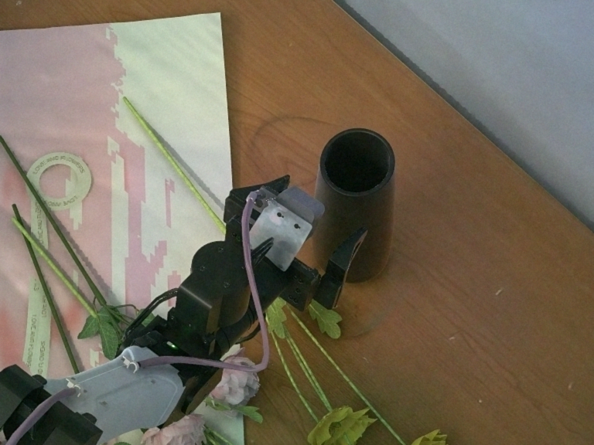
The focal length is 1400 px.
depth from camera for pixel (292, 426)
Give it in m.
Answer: 1.50
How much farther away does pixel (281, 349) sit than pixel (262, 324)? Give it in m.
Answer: 0.32
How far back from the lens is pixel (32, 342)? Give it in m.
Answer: 1.54
